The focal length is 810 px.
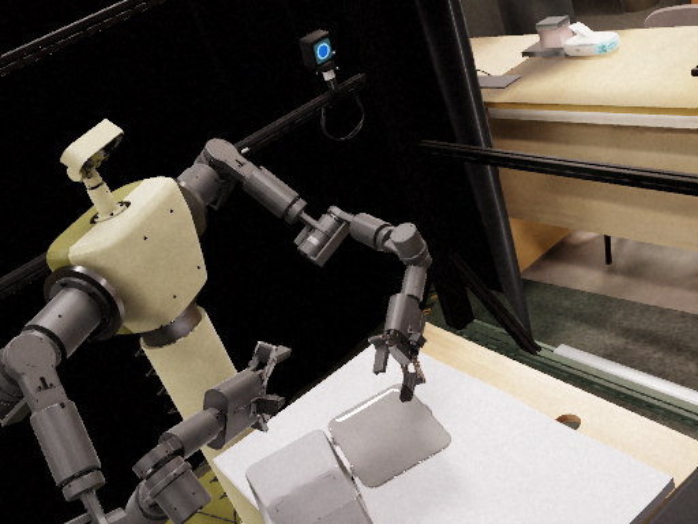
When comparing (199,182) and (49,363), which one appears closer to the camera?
(49,363)

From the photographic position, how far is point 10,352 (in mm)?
1327

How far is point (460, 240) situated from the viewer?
3.181m

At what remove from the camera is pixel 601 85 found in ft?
8.599

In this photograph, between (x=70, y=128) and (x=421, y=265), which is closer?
(x=421, y=265)

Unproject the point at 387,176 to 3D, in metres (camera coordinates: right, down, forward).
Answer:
(0.154, -0.338, 3.205)

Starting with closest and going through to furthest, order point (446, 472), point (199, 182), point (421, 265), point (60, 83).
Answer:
point (446, 472) → point (421, 265) → point (199, 182) → point (60, 83)

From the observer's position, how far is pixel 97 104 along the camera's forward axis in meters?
2.434

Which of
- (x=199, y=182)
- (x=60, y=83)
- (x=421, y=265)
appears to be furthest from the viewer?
(x=60, y=83)

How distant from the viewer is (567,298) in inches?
118.93

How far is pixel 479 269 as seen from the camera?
3.210m

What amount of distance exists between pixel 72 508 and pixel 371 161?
5.356 feet

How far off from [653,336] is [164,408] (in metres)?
1.664

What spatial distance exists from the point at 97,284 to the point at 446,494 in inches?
29.26

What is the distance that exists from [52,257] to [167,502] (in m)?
0.684

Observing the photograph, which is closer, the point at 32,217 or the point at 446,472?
the point at 446,472

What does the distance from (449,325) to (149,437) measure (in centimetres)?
116.0

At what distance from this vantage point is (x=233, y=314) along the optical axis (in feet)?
9.295

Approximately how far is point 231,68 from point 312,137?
0.403 meters

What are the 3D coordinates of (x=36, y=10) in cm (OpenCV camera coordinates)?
(-88.2, -70.9, 227.8)

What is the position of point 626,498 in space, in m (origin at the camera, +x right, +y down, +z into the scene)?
(0.443, 0.377, 1.289)

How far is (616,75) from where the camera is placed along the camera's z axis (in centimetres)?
264.7

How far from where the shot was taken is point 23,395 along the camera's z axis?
1.326 m
